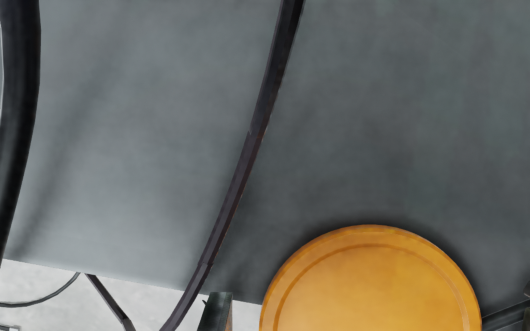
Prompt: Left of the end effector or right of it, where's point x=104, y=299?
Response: left

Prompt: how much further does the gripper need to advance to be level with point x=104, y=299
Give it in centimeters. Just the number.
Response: 7.5

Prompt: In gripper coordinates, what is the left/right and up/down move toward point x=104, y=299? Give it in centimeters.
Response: left by 11.3 / down by 3.4

